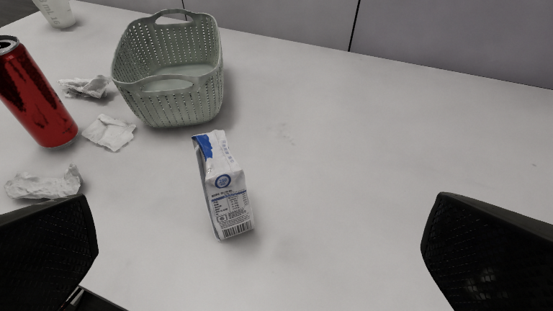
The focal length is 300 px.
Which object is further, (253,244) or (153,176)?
(153,176)

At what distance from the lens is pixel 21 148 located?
434mm

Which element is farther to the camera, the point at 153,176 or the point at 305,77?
the point at 305,77

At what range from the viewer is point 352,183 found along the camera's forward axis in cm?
38.9

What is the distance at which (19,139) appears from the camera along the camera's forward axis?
1.468ft

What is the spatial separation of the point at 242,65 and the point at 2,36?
0.352 metres

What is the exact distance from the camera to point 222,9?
669 millimetres

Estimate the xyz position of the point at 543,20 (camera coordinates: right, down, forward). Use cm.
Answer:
(42.2, -21.3, 46.7)

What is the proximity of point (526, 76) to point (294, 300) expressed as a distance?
0.568 meters

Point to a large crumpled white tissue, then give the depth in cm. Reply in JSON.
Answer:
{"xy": [27, 190], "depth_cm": 36.1}

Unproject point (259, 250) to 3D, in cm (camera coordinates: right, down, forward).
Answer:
(-1.9, 10.5, 32.7)

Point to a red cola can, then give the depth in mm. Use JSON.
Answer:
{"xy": [19, 72], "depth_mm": 350}

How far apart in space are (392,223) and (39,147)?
1.650ft

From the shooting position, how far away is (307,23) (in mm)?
616

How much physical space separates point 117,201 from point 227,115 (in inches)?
8.10

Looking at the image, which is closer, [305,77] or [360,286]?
[360,286]

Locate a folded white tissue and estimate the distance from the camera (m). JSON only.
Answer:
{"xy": [106, 137], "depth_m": 0.438}

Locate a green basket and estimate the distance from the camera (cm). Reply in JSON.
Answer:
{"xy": [189, 98], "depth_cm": 41.4}

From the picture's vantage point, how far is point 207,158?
10.85 inches

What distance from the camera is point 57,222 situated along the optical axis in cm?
7.5

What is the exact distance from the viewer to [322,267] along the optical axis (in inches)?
12.36
